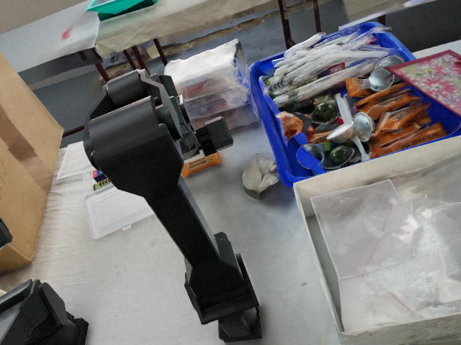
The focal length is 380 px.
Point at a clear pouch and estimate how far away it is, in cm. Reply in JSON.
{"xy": [374, 227], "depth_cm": 56.8}
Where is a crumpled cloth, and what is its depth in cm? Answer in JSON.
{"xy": [258, 170], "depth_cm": 75.2}
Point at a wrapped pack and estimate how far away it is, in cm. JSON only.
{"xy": [199, 108], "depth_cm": 85.5}
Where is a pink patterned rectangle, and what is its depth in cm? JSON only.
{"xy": [444, 84], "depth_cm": 65.5}
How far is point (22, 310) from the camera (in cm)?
54.0
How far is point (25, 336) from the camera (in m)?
0.514
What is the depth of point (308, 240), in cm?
53.0
